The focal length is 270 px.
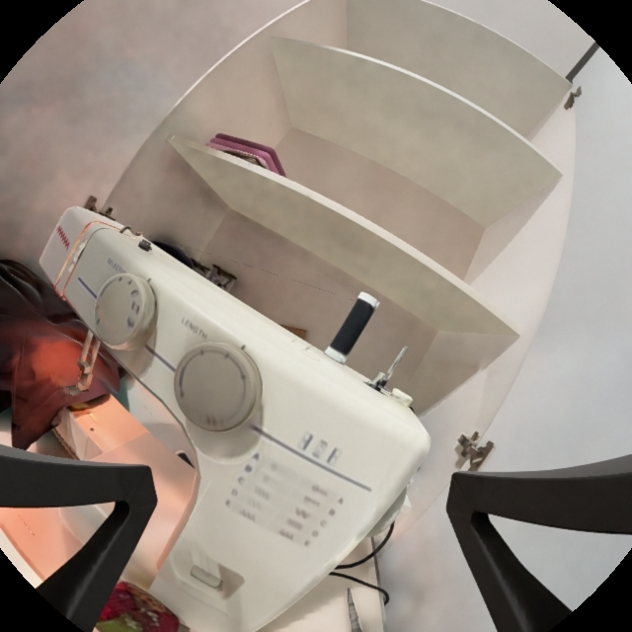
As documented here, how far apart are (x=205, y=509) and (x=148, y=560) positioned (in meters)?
0.096

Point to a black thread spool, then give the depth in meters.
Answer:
(344, 344), 0.206 meters

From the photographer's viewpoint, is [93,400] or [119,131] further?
[119,131]

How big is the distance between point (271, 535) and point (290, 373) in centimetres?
9.7

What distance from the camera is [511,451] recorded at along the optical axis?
0.270 m

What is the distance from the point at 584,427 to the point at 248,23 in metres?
0.984

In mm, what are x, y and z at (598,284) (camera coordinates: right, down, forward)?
(399, -44, 229)

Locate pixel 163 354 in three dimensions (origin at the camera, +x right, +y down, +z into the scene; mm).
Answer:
(-84, 21, 132)

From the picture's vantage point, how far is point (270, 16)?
38.8 centimetres

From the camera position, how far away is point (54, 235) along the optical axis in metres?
0.148

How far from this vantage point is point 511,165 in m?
0.508

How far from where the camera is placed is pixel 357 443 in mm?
123

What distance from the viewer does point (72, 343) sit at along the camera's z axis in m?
0.255

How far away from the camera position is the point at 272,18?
15.69 inches

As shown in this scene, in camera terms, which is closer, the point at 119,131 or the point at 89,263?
the point at 89,263

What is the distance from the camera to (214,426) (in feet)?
0.368

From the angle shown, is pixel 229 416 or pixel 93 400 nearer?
pixel 229 416

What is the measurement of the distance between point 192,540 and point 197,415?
96mm

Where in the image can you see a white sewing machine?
(270, 509)
